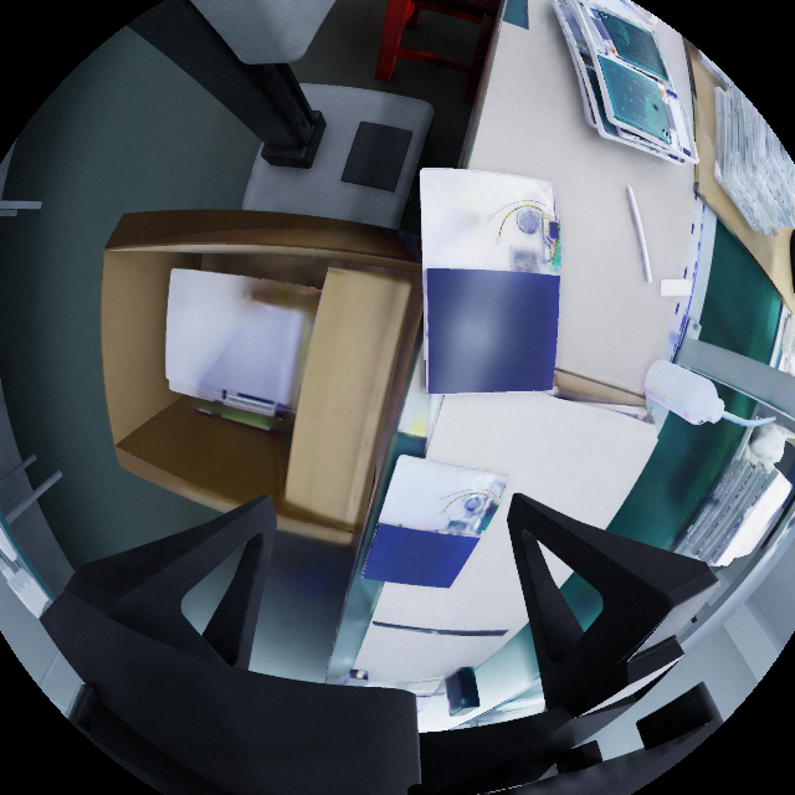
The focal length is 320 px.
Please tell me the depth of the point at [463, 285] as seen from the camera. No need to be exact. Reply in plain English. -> From the look of it, the point at [463, 285] is 12 in from the camera.
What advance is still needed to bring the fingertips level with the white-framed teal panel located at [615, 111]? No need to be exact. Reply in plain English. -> Along where the gripper points, the separation between its tips and the white-framed teal panel located at [615, 111] is 7 in.
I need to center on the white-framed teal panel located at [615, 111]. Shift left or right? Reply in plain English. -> Compared with the jaws, the white-framed teal panel located at [615, 111] is off to the right.
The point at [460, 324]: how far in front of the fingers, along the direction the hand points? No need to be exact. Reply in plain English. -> Along the tool axis, the point at [460, 324] sits beyond the tool tip by 9 in.
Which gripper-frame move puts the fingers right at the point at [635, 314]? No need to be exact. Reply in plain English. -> Relative to the jaws and in their own frame, the point at [635, 314] is 12 in to the right, 2 in up and 10 in forward.
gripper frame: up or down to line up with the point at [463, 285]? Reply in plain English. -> For pointing at the point at [463, 285], the required vertical shift in the gripper's frame is up.
